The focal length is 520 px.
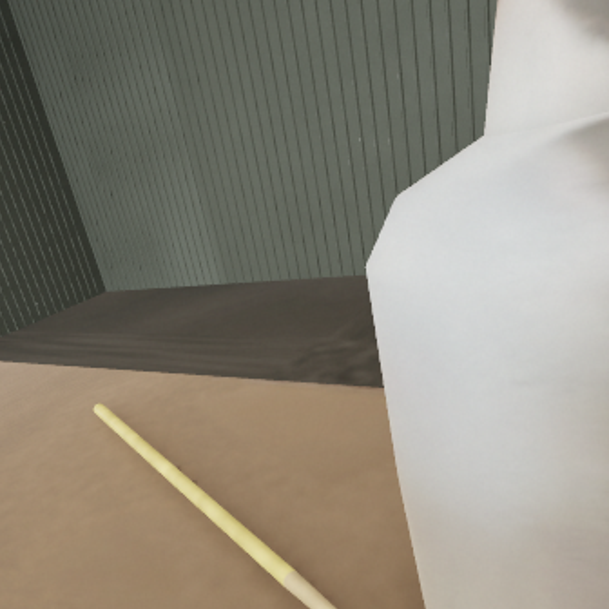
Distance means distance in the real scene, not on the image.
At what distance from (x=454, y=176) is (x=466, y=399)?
0.029m

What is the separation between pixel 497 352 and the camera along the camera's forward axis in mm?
66

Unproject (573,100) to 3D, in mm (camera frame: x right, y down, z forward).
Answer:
(29, -21, 72)

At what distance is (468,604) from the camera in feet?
0.275

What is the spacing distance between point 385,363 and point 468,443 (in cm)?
1.9

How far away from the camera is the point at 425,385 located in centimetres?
7.5

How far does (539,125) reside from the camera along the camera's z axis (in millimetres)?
74

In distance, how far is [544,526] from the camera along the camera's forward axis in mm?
71

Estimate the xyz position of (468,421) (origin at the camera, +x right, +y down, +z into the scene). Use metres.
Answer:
(0.021, 0.017, 0.071)

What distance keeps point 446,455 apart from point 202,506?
0.103m

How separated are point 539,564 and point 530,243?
0.044 meters

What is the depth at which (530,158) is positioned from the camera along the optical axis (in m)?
0.070

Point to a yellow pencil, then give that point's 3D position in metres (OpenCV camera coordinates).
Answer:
[323, 608], at (0.004, 0.071, 0.110)

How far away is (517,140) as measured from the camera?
0.245ft

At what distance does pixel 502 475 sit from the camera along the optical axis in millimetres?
71
